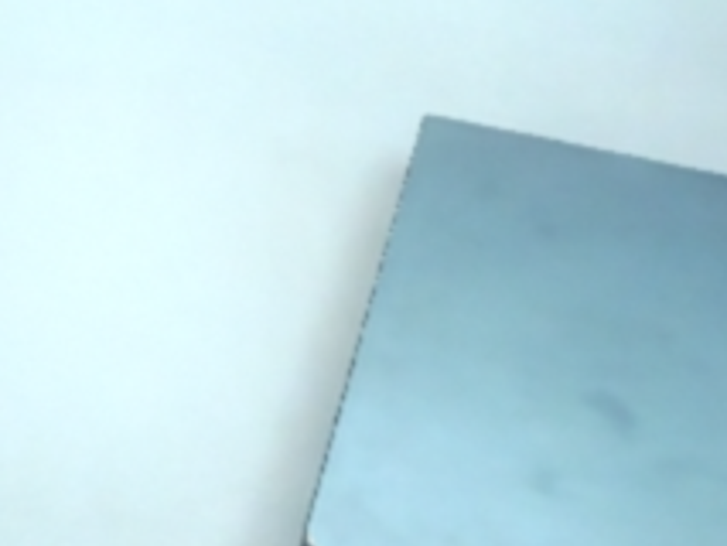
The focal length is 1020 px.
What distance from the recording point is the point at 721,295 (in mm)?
355

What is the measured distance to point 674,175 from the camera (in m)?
0.412

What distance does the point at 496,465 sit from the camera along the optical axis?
27.4 cm

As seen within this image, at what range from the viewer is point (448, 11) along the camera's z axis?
1.838 ft

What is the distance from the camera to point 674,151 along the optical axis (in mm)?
475

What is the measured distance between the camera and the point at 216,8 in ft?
1.714

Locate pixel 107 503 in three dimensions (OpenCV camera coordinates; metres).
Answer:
(-0.068, 0.061, 0.265)

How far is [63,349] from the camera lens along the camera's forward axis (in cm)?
30.6

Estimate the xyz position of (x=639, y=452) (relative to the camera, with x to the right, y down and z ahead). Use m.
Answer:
(0.066, 0.046, 0.290)

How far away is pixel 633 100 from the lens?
508 millimetres

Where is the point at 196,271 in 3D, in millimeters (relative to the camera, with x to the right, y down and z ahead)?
(-58, -1, 350)

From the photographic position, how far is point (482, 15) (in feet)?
1.846
